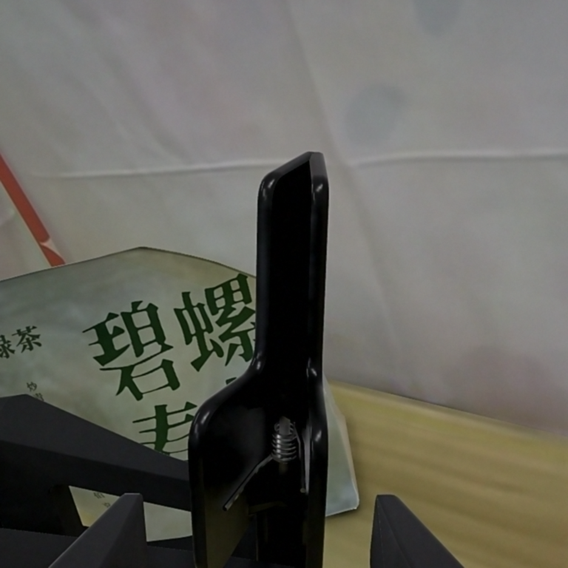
more remote of the spot at pixel (435, 557) and the black plastic clip at (244, 463): the black plastic clip at (244, 463)
farther from viewpoint the spot at pixel (285, 420) vs the spot at pixel (357, 529): the spot at pixel (357, 529)
the spot at pixel (321, 197) depth from viewpoint: 10.9 cm
depth excess of the spot at pixel (208, 298) over the spot at pixel (259, 559): 19.6 cm
depth of the spot at pixel (270, 427): 13.0 cm
the black plastic clip at (244, 463)–the spot at pixel (270, 427) distance: 1.0 cm
